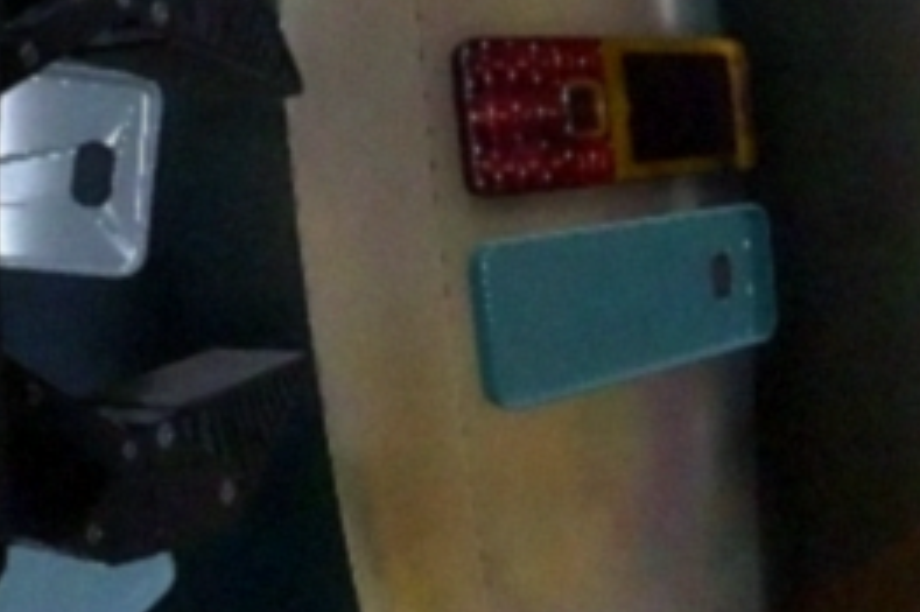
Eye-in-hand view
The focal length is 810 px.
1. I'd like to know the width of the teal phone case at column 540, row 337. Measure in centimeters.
6.1
